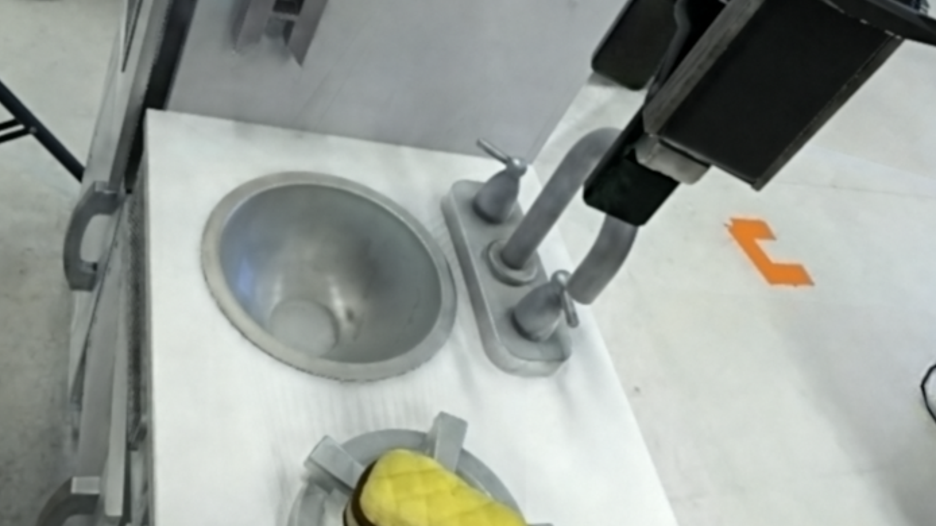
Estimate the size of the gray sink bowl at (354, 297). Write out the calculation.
Real span ≈ 16.5 cm
Opposite edges: (209, 216), (448, 336)
Apparent span = sqrt((448 - 209)^2 + (336 - 216)^2) = 267 px
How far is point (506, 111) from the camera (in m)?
0.692
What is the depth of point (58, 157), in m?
0.972
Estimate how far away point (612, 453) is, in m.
0.566
